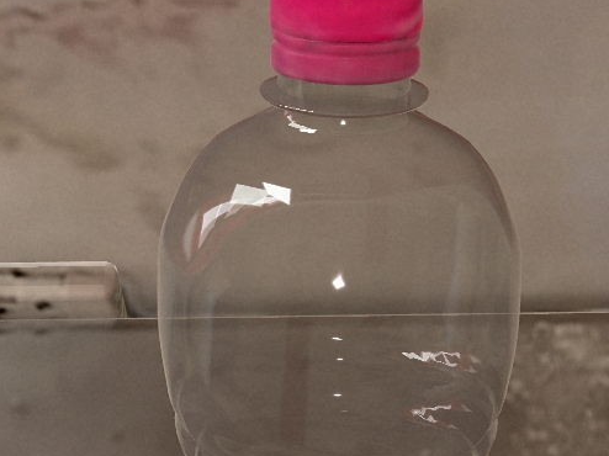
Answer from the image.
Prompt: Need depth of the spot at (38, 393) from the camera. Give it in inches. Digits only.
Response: 19.1

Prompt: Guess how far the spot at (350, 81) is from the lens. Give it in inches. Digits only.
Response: 10.0

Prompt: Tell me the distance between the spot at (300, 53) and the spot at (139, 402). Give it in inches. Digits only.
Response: 9.9

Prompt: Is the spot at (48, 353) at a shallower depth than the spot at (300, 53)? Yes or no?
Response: no

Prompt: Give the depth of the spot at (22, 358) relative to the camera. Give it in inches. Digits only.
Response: 19.4

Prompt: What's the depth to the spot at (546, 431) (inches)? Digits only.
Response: 18.6

